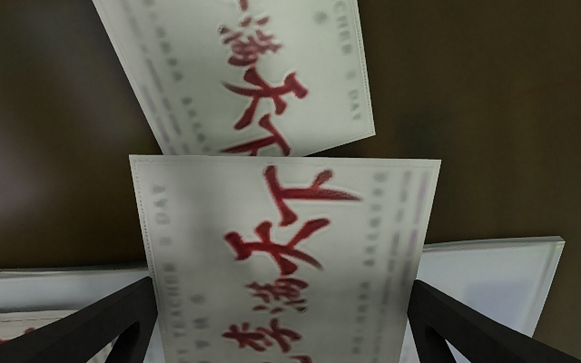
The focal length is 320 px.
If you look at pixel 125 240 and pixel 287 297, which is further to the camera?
pixel 125 240

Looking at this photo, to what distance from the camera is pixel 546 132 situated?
15.8 centimetres

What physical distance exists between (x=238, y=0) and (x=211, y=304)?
0.109 meters

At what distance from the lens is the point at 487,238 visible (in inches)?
6.99

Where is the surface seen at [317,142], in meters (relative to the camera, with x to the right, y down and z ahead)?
(0.012, -0.017, 0.140)

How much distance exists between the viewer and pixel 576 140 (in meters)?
0.163

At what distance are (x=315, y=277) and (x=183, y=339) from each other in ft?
0.182

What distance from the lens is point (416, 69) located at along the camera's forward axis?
136mm

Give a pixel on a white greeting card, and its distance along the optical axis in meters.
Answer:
(58, 313), 0.144 meters

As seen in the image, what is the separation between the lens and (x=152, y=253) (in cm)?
10.3

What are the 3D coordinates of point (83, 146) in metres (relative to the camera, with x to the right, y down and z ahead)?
(-0.083, -0.014, 0.127)

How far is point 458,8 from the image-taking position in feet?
0.426

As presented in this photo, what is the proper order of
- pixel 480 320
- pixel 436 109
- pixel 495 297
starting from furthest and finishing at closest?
pixel 495 297 > pixel 436 109 > pixel 480 320

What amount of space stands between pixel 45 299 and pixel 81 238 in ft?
0.115

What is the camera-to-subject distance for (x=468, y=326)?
0.077 meters

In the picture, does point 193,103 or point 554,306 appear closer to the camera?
point 193,103

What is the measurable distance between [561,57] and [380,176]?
4.83 inches

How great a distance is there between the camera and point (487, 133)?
6.04 inches
